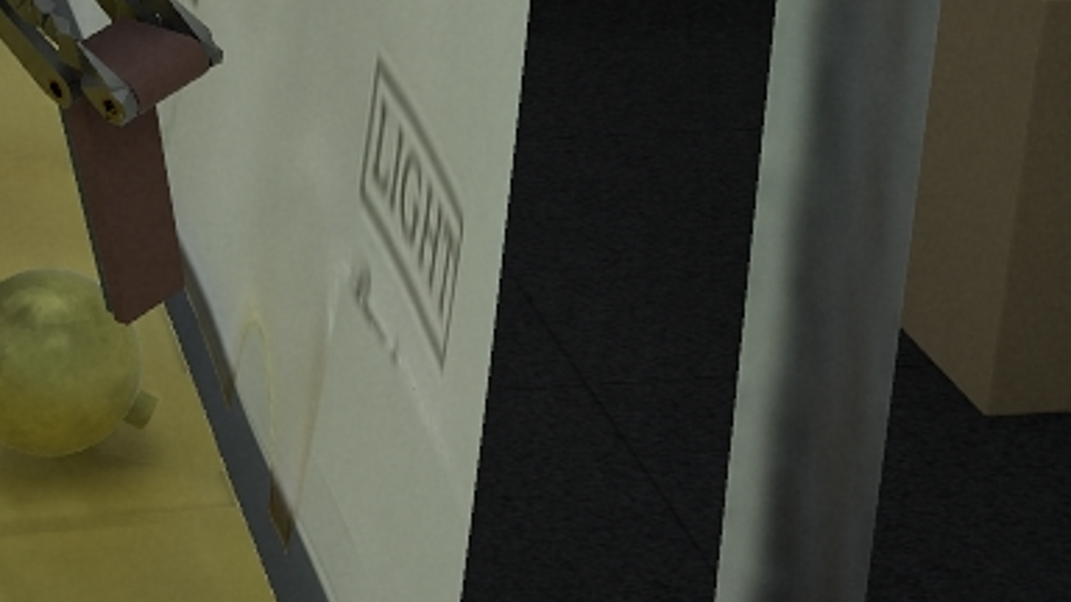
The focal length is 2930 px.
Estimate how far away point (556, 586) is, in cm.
222.2
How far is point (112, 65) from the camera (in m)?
0.661
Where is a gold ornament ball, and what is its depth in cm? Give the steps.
Pixel: (73, 391)
Opposite edges: (22, 272), (74, 451)
Size in the image = √((74 − 22)² + (451 − 272)²) = 186 px
True size ≈ 4.8 cm
Distance = focal length × true size ÷ size in the image = 2930 × 4.8 ÷ 186 = 75.6 cm
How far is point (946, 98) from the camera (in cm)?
253.8
